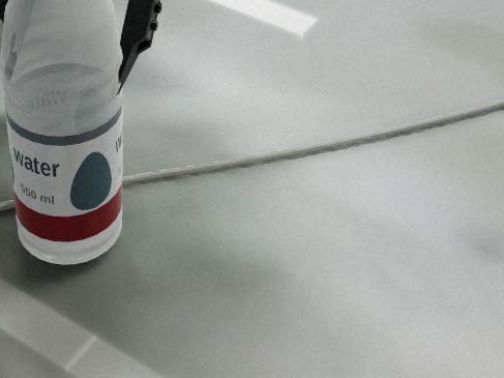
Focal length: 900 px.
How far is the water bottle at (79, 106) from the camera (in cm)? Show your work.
True span ≈ 6.2 cm
Opposite edges: (5, 110), (122, 105)
Span in pixels = √((122 − 5)² + (110 − 105)²) = 117 px
Depth = focal length × true span / span in pixels = 900 × 6.2 / 117 = 47.7 cm
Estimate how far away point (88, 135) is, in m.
0.468
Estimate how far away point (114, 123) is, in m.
0.480
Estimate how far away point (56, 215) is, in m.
0.499
